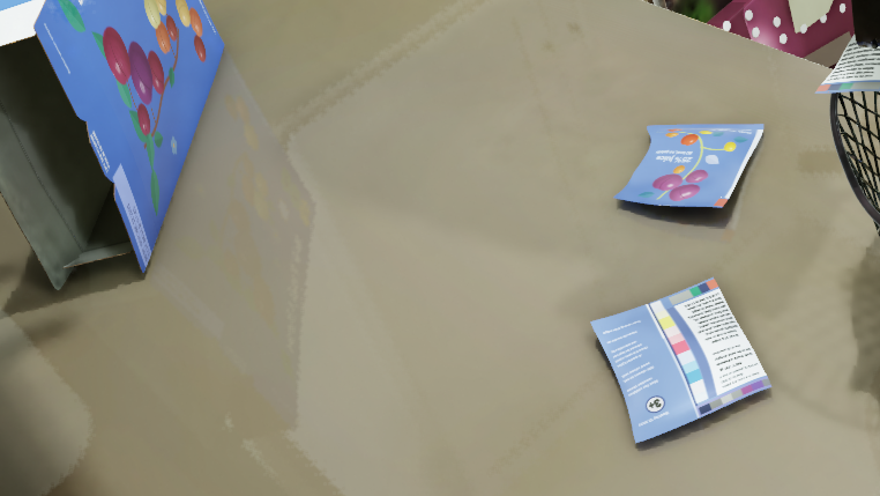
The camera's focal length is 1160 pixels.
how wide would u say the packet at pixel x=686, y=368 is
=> 6.3 centimetres.
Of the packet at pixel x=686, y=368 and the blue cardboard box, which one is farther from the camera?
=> The blue cardboard box.
